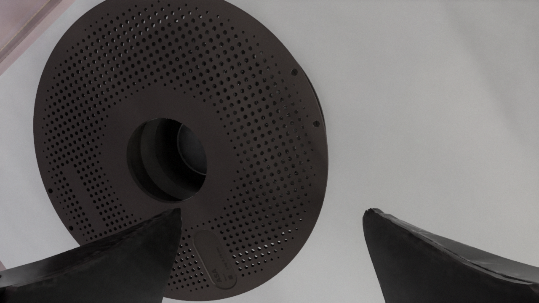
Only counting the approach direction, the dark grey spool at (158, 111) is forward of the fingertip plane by 6 cm.
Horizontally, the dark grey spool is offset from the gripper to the left.
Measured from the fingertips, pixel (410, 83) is 14 cm away.
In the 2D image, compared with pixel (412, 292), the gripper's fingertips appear higher.
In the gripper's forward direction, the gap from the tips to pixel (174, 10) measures 9 cm.
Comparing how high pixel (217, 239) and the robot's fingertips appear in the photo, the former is lower.
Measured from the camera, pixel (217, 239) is 18 cm away.
